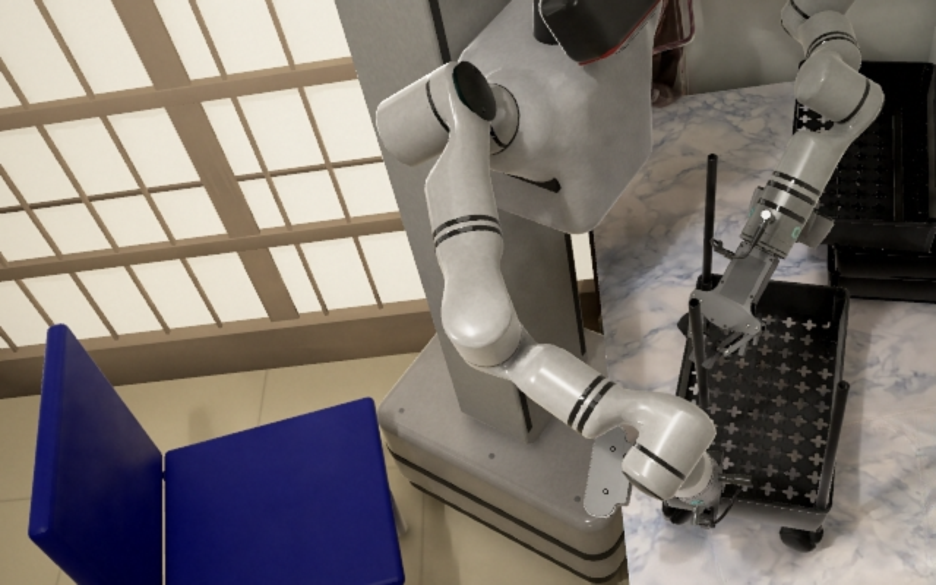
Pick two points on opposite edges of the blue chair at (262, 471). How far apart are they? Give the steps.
True size ≈ 58.6 cm
Endpoints: (35, 450), (388, 484)
Size in pixels = √((388 − 35)² + (484 − 450)²) = 355 px
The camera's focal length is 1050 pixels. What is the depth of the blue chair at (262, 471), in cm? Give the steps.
Distance from the camera = focal length × true size / size in pixels = 1050 × 58.6 / 355 = 173.3 cm
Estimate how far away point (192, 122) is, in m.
1.998
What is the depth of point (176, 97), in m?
1.948
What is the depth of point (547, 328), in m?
1.816
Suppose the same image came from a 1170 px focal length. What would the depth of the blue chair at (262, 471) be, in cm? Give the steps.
Distance from the camera = focal length × true size / size in pixels = 1170 × 58.6 / 355 = 193.1 cm
